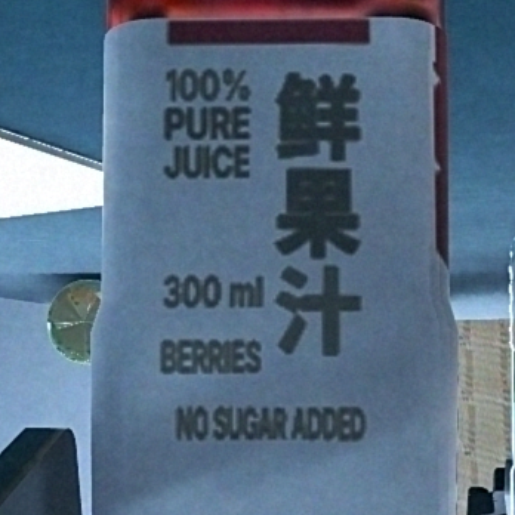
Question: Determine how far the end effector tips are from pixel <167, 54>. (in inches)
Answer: 2.9

